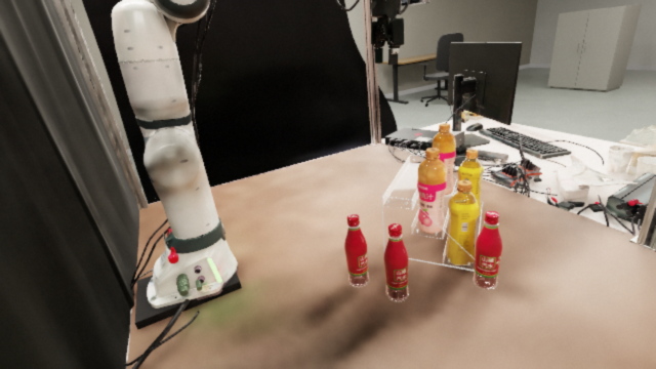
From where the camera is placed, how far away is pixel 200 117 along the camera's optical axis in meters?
1.39

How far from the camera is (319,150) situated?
67.58 inches

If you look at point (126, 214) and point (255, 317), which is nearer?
point (255, 317)

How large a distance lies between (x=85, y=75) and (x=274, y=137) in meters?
0.74

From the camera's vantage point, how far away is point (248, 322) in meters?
0.72

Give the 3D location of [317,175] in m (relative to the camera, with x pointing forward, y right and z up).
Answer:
(1.454, -0.048, 0.039)

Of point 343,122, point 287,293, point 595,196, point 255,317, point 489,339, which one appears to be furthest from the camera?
point 343,122

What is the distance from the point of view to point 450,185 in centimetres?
97.4

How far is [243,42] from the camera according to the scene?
1357 mm

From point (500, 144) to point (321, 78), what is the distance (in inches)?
36.36

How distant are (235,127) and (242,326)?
969 millimetres

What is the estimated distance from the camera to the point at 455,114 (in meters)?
1.59

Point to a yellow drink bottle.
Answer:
[467,212]

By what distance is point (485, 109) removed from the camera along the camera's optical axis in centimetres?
153.0

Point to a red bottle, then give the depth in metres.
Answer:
(401, 259), 0.681 metres

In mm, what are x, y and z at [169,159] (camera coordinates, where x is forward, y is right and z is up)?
(621, -300, 48)

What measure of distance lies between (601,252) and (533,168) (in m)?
0.46

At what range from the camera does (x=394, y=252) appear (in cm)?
68.0

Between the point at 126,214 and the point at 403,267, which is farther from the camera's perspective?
the point at 126,214

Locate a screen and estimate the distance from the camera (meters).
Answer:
[490, 101], 1.482 meters
